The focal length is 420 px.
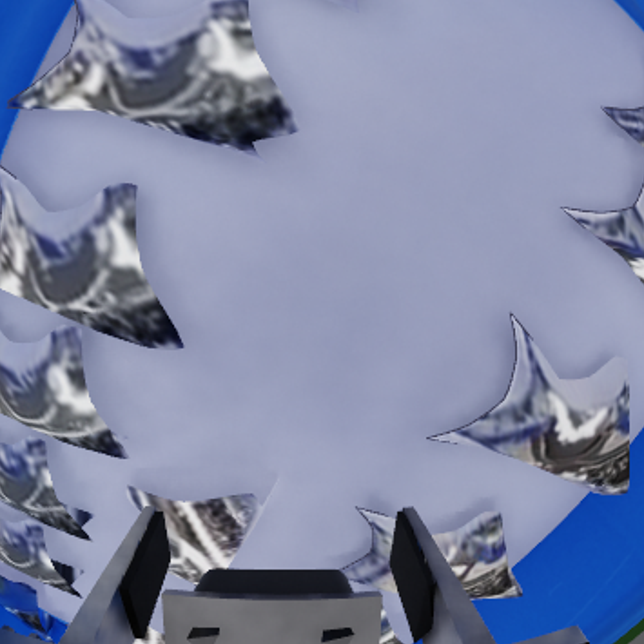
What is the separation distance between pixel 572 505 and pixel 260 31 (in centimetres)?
27.2

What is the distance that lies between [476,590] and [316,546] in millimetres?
89

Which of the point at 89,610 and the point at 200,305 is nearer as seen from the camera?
the point at 89,610

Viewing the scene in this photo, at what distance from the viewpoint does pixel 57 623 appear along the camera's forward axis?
226mm

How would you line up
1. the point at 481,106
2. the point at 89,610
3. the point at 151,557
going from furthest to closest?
the point at 481,106 → the point at 151,557 → the point at 89,610

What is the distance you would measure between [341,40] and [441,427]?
0.528 feet

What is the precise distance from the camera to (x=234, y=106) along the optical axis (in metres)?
0.11

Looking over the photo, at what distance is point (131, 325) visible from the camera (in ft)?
0.44

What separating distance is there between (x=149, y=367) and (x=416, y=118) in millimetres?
144

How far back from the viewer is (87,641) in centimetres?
6.5

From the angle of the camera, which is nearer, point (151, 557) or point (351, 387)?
point (151, 557)

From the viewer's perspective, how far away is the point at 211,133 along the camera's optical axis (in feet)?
0.40

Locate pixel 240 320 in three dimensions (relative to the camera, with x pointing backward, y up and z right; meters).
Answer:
(-0.161, 0.001, -0.031)

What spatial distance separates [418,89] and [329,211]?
58mm

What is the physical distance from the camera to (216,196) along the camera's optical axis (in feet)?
0.48

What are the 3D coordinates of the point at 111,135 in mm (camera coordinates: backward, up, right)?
(-138, 74, -79)

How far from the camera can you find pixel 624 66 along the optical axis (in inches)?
5.12

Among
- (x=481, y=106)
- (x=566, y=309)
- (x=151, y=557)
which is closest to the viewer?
(x=151, y=557)

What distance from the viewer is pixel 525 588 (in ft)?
0.63

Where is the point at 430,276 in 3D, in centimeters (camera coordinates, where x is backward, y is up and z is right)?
(-15.7, 1.8, 4.2)

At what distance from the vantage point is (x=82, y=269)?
0.421 ft

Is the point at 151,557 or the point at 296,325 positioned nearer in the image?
the point at 151,557
